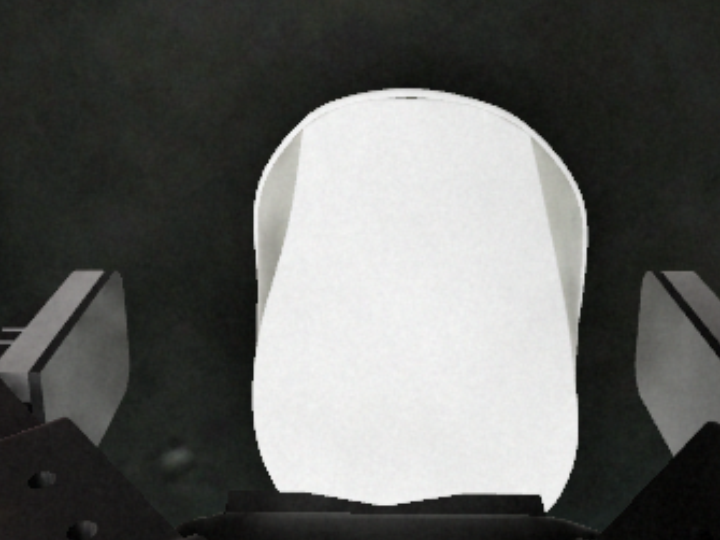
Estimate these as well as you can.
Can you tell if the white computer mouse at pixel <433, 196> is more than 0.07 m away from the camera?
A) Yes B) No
A
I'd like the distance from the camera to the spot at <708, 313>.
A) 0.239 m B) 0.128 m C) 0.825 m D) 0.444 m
B
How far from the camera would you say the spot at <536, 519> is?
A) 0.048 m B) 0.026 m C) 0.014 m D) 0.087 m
D
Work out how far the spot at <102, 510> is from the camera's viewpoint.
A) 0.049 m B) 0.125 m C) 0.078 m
C
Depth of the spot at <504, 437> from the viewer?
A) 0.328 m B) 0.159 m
B
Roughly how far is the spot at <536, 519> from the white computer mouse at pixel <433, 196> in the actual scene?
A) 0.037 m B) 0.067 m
B
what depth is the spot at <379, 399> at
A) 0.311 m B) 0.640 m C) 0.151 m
C
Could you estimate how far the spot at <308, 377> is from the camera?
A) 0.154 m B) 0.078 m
A
